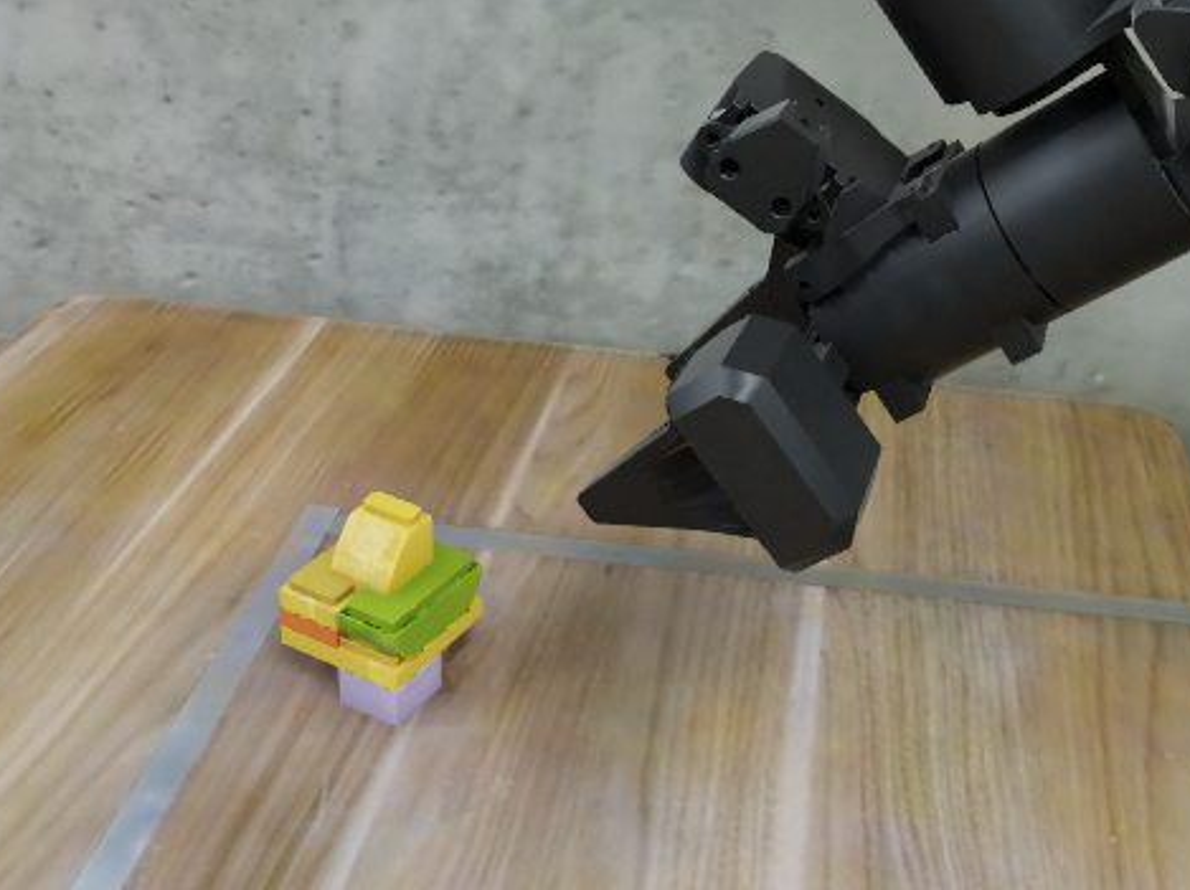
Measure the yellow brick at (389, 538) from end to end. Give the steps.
Real size ≈ 4.0 cm
Edges: (370, 588), (404, 502)
Apparent size = √((404 − 370)² + (588 − 502)²) = 92 px
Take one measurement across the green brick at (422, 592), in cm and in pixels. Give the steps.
Real size ≈ 6.2 cm
Edges: (368, 641), (468, 552)
Apparent size = √((468 − 368)² + (641 − 552)²) = 134 px
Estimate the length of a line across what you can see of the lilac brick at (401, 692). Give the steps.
Real size ≈ 4.2 cm
Edges: (342, 702), (438, 687)
Apparent size = √((438 − 342)² + (702 − 687)²) = 97 px
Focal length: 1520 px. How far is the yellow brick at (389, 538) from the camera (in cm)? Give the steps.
Distance from the camera = focal length × real size ÷ apparent size = 1520 × 4.0 ÷ 92 = 66.1 cm
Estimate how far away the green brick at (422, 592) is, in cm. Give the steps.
Distance from the camera = focal length × real size ÷ apparent size = 1520 × 6.2 ÷ 134 = 70.3 cm
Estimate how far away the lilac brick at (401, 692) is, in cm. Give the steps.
Distance from the camera = focal length × real size ÷ apparent size = 1520 × 4.2 ÷ 97 = 65.8 cm
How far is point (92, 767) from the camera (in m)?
0.630
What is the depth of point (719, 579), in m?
0.781
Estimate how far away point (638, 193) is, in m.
0.970
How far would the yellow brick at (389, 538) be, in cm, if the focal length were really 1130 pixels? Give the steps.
Distance from the camera = focal length × real size ÷ apparent size = 1130 × 4.0 ÷ 92 = 49.1 cm
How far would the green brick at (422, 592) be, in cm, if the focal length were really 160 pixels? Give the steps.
Distance from the camera = focal length × real size ÷ apparent size = 160 × 6.2 ÷ 134 = 7.4 cm
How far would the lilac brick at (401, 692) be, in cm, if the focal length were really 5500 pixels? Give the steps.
Distance from the camera = focal length × real size ÷ apparent size = 5500 × 4.2 ÷ 97 = 238.1 cm
